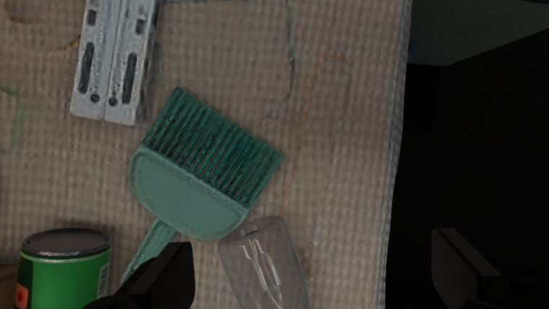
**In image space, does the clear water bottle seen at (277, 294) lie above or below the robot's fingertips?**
below

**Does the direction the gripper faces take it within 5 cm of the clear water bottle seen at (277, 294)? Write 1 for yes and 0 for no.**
0

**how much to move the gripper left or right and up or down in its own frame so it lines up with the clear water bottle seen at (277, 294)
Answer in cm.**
left: 2.6 cm, down: 11.1 cm

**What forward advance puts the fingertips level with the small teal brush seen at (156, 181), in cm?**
~22.8 cm

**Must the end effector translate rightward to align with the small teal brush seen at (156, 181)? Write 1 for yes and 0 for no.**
0

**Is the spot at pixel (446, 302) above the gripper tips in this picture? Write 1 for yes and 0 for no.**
0

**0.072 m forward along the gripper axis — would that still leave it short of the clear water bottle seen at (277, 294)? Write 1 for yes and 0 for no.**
1

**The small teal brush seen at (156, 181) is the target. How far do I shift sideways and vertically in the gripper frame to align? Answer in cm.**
left: 14.2 cm, down: 3.1 cm

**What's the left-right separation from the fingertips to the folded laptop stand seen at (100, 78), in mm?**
left: 190 mm

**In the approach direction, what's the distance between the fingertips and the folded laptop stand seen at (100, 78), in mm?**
~232 mm

